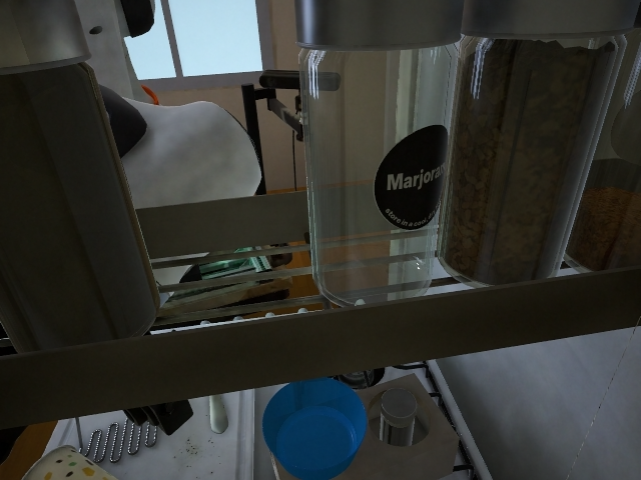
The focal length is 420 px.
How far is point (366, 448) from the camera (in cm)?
50.4
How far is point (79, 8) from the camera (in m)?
0.41
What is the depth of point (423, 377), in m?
0.72
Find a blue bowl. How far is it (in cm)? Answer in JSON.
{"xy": [326, 430], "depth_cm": 51.9}
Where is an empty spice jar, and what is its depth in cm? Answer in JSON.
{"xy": [376, 186], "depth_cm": 11.0}
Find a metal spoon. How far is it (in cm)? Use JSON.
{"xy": [220, 417], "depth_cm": 60.6}
